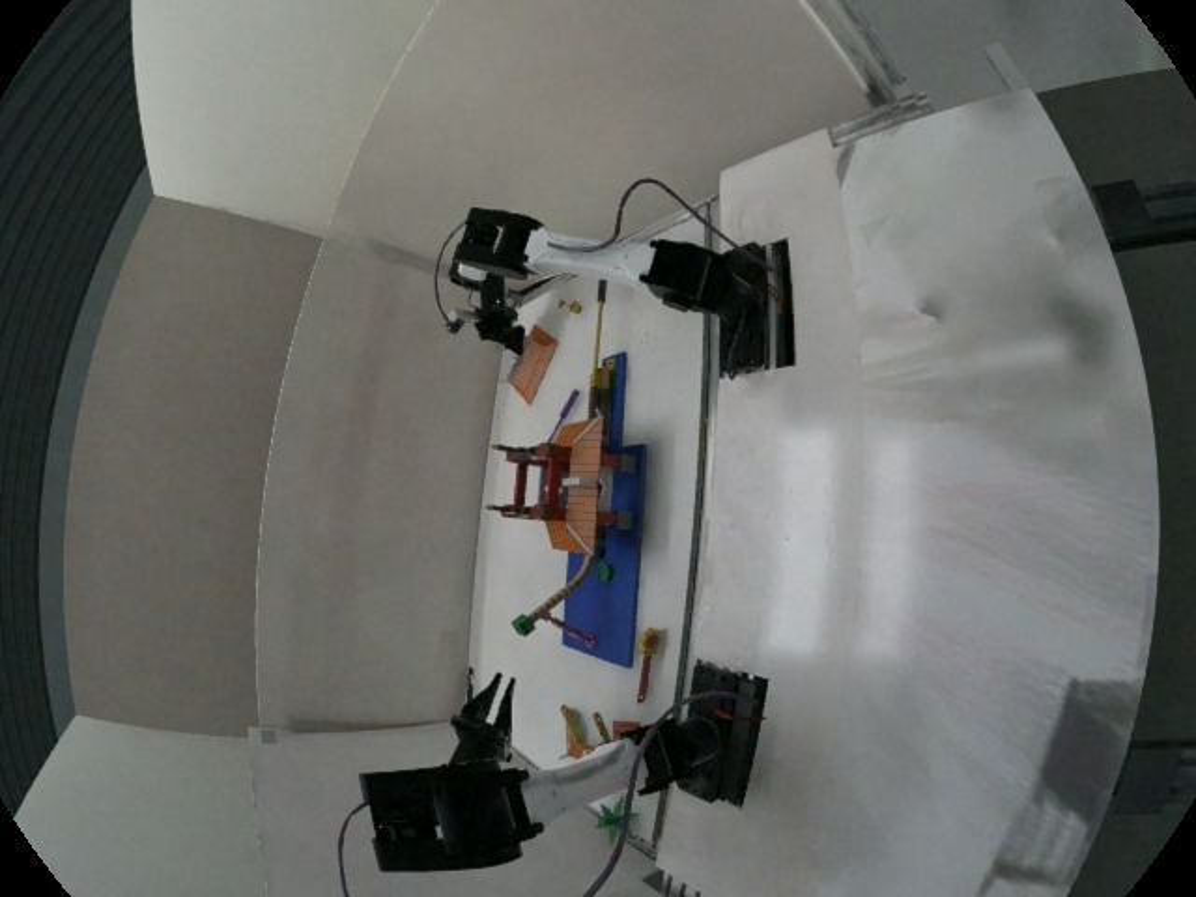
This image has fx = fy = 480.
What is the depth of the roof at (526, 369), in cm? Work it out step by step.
Physical size ≈ 15.9 cm
Opposite edges: (516, 390), (545, 333)
Apparent size = √((545 - 516)² + (390 - 333)²) = 64 px
Distance = focal length × physical size / apparent size = 480 × 15.9 / 64 = 119.2 cm
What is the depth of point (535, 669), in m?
0.93
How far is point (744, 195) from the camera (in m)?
0.69
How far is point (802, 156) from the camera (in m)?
0.61
